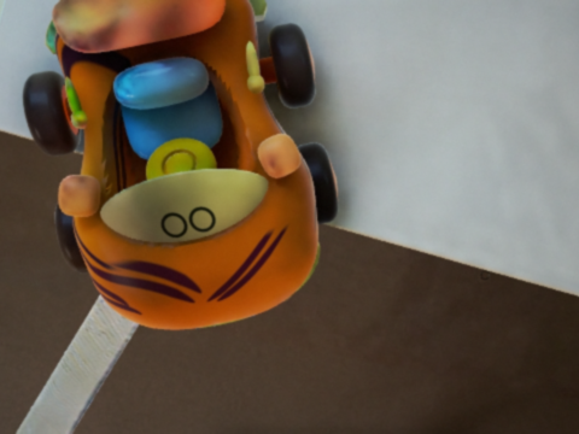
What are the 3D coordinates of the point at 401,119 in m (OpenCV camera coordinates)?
(0.042, -0.037, 0.302)

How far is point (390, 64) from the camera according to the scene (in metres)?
0.299

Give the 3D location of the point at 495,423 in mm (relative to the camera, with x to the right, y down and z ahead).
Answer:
(374, 376, 1442)

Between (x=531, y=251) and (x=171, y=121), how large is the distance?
150mm

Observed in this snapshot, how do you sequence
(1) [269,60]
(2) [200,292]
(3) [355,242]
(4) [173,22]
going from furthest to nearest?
(3) [355,242] > (1) [269,60] > (2) [200,292] > (4) [173,22]

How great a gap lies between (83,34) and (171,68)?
0.026 meters

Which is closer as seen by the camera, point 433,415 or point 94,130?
point 94,130

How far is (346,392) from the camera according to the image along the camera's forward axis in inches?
56.14

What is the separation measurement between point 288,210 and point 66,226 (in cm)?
7.9

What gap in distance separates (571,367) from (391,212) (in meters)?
1.248

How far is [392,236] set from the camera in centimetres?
30.8

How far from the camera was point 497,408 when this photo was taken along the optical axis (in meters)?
1.438

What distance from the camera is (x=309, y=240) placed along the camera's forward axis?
10.17 inches

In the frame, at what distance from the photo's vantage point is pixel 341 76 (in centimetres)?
29.9

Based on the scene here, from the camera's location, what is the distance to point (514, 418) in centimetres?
144.2

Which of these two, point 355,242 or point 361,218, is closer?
point 361,218

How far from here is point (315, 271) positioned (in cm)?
139.2
